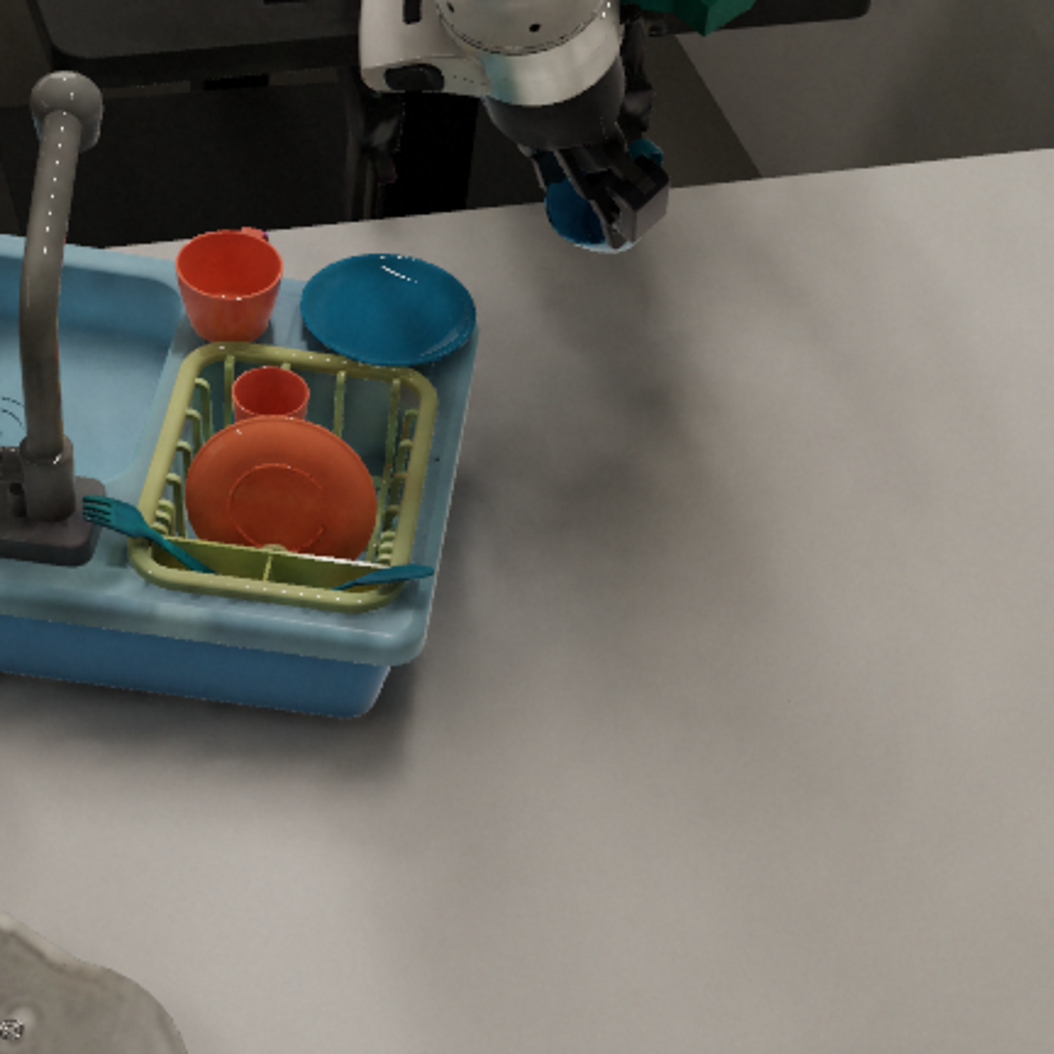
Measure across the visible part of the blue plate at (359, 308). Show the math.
Physical span: about 10.0 cm
Endpoints: (300, 311), (475, 311)
Span in the image = 475 - 300 = 175 px
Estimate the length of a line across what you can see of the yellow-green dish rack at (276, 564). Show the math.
Physical span: about 14.2 cm
Endpoints: (154, 456), (421, 500)
Span in the image = sqrt((421 - 154)^2 + (500 - 456)^2) = 271 px
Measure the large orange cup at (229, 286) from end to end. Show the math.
Physical span: about 6.4 cm
Endpoints: (229, 232), (229, 340)
Span in the image = 340 - 232 = 108 px
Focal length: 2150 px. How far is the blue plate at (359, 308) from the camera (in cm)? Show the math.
Depth = focal length * physical span / span in the image = 2150 * 10.0 / 175 = 122.9 cm
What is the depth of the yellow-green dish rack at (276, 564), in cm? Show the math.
Depth = focal length * physical span / span in the image = 2150 * 14.2 / 271 = 112.7 cm
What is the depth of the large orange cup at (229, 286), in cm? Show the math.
Depth = focal length * physical span / span in the image = 2150 * 6.4 / 108 = 127.4 cm
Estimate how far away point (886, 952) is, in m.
1.124
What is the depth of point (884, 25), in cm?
232.0
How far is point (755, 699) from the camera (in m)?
1.227
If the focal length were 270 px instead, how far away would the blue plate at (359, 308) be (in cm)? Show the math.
Depth = focal length * physical span / span in the image = 270 * 10.0 / 175 = 15.4 cm
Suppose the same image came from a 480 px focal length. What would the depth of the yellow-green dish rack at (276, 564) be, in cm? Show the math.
Depth = focal length * physical span / span in the image = 480 * 14.2 / 271 = 25.2 cm
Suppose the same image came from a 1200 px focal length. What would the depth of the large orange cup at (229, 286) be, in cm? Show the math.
Depth = focal length * physical span / span in the image = 1200 * 6.4 / 108 = 71.1 cm
